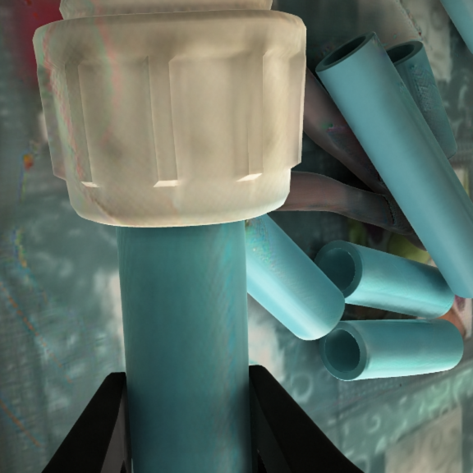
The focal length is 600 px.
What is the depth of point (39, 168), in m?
0.151
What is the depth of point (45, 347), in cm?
15.7
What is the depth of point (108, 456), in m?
0.081
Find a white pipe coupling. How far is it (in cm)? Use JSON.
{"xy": [169, 127], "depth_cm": 7.6}
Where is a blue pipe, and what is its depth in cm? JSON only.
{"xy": [404, 160], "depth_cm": 19.4}
